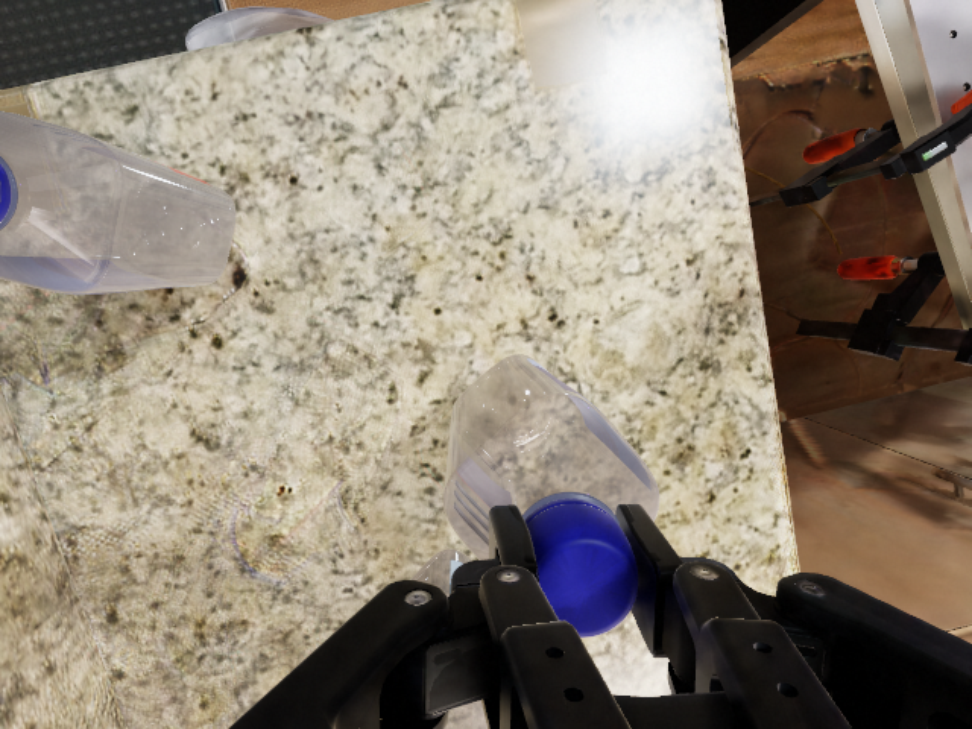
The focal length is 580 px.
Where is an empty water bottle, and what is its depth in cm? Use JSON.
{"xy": [145, 214], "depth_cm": 23.9}
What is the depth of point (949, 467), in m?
0.84
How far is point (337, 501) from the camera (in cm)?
37.6
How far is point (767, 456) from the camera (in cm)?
39.2
